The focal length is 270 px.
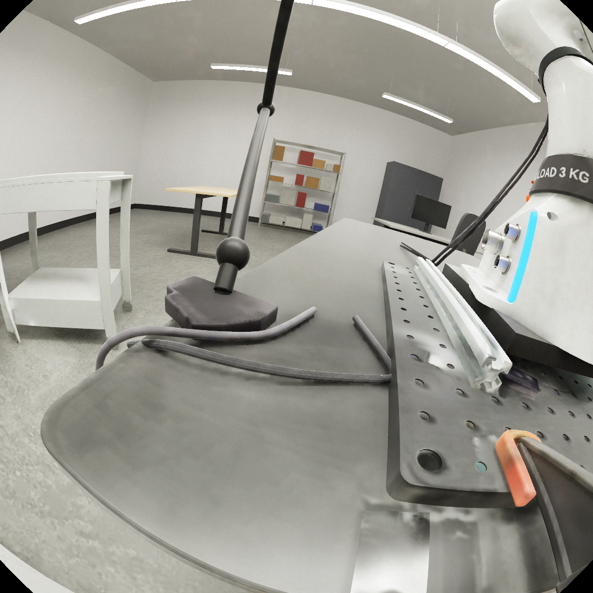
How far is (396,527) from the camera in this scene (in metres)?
0.065

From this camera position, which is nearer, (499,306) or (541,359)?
(541,359)

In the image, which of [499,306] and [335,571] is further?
[499,306]

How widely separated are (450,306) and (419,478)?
6.16 inches

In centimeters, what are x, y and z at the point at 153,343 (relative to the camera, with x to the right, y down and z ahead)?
(-7.5, 2.4, 12.8)

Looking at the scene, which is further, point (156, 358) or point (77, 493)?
point (77, 493)

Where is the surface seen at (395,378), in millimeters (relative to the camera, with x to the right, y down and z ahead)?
(51, 43, 132)

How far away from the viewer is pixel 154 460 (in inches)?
2.95

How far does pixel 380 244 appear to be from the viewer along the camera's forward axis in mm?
624

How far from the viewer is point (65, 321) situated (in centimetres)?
106.2

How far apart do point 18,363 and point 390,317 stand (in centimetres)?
169.0

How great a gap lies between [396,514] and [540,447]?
0.062 meters

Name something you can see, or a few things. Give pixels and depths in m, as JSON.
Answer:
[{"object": "trolley", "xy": [96, 306], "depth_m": 1.105}]

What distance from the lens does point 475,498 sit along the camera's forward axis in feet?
0.220

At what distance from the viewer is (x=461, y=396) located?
0.389ft

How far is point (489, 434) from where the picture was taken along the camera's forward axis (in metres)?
0.093

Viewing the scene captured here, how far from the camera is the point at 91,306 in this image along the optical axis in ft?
3.594
